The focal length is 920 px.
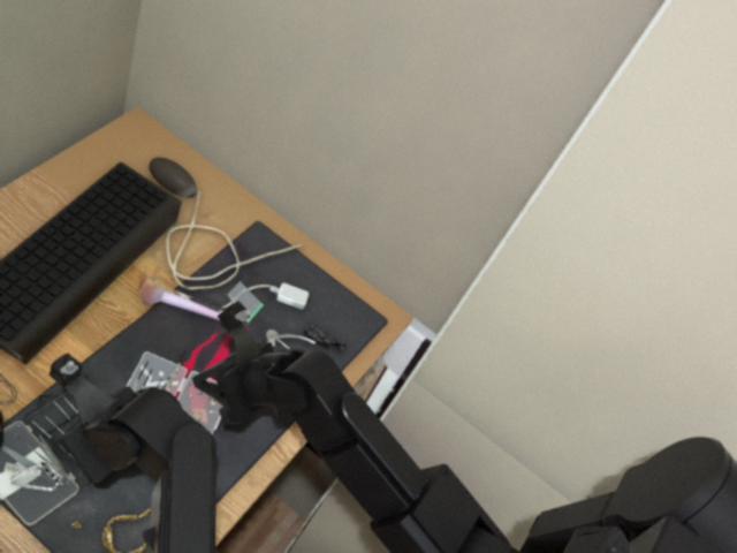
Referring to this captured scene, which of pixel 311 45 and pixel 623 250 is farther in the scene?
pixel 311 45

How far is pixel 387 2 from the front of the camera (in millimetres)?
1194

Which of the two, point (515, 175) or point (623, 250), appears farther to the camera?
point (515, 175)

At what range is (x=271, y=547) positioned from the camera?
201.5 centimetres

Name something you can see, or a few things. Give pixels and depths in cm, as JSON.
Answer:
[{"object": "white cord", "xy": [211, 287], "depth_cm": 139.8}, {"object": "black keyboard", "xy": [91, 248], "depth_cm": 135.9}, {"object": "black mouse", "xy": [159, 168], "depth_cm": 148.7}, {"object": "lavender makeup brush", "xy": [161, 293], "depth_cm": 133.7}]

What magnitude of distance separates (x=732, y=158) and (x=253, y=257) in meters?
0.829

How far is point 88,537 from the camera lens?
112.3 cm

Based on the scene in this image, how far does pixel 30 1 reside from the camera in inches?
47.92

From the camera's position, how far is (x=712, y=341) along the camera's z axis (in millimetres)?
932

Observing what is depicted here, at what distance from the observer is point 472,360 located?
114.0 centimetres

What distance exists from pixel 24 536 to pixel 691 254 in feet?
2.704

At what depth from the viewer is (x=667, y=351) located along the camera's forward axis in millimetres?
970

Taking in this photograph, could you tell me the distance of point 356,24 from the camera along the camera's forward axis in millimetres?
1241

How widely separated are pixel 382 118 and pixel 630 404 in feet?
1.746

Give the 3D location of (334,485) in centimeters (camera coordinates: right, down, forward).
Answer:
(-5.5, 33.6, 148.2)

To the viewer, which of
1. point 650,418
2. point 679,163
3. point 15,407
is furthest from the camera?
point 15,407

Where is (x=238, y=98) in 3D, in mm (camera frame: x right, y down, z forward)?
(-203, -279, 1442)

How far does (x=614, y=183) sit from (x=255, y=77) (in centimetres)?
68.5
